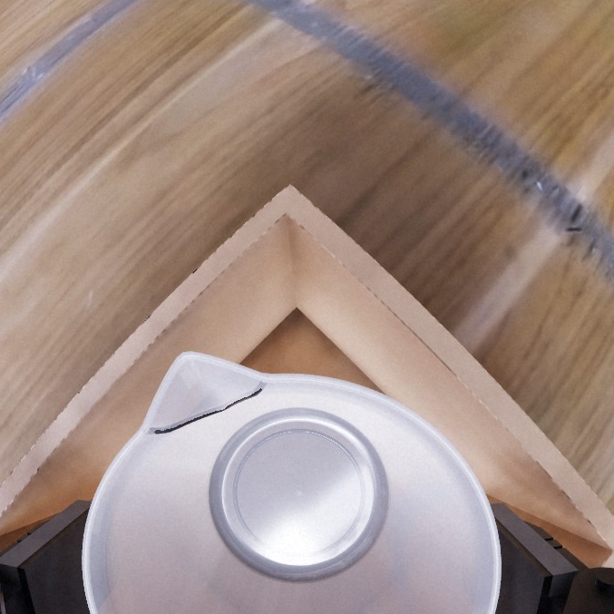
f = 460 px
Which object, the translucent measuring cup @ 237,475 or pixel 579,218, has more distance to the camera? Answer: pixel 579,218
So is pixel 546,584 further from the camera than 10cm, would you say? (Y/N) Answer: N
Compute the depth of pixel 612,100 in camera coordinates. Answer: approx. 21cm
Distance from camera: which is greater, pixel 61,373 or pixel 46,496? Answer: pixel 61,373
